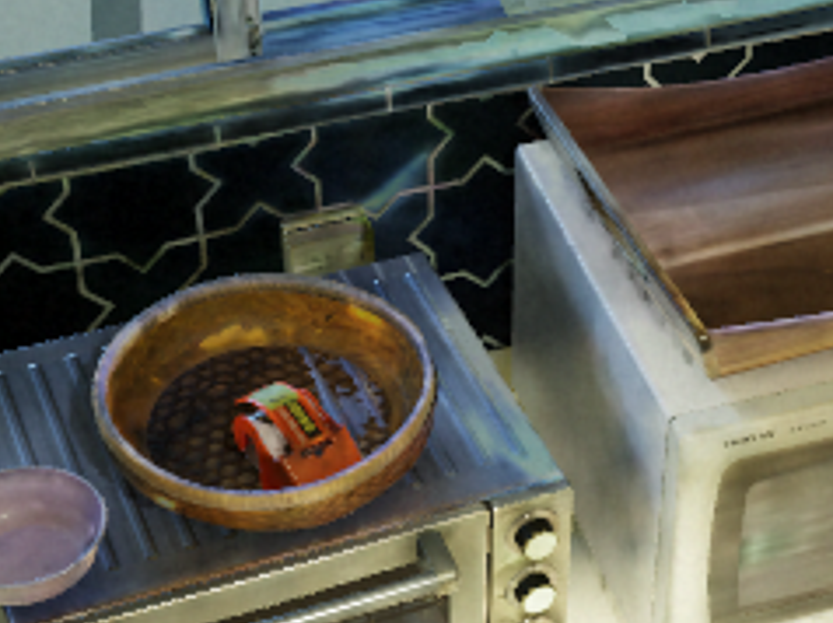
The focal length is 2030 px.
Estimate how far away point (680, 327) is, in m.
1.540
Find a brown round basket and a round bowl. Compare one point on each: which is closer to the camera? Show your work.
Brown round basket: pixel (190, 376), depth ≈ 159.2 cm
Round bowl: pixel (1, 558), depth ≈ 143.4 cm
Compare the depths: 143.4 < 159.2
Answer: round bowl
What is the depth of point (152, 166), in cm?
172.8
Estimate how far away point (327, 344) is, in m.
1.628
